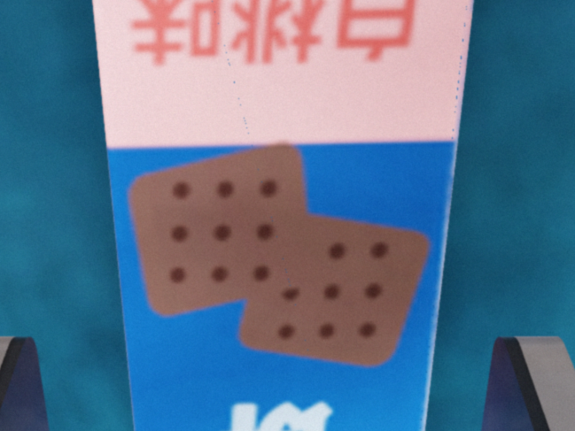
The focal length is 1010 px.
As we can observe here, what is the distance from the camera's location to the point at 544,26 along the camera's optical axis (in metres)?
0.193

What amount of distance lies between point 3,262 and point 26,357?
11.0cm

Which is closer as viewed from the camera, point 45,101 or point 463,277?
point 45,101

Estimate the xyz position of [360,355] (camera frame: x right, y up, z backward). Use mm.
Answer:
(12, -23, -168)

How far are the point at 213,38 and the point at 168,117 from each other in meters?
0.014

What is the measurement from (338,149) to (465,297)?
0.088 metres

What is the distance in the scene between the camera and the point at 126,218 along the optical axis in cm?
15.4

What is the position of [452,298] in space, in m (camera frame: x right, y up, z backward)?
(0.037, -0.018, -0.226)

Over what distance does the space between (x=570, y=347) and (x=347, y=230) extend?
9.9 cm

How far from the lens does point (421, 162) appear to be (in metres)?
0.150

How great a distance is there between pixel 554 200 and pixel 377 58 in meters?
0.086

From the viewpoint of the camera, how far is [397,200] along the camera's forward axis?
153mm

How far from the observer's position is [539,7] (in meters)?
0.191

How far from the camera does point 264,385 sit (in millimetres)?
172

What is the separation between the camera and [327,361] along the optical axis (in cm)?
16.9

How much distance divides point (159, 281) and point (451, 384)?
0.102m

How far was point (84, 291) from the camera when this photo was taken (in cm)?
22.3

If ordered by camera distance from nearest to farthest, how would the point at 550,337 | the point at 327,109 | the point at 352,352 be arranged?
the point at 550,337 < the point at 327,109 < the point at 352,352

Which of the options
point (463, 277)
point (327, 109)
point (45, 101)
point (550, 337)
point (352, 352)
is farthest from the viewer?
point (463, 277)

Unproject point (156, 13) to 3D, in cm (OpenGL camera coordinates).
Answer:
(-1.8, 2.7, -13.7)

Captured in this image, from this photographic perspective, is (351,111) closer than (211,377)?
Yes

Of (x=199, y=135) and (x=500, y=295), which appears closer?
(x=199, y=135)

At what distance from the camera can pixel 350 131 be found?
147mm
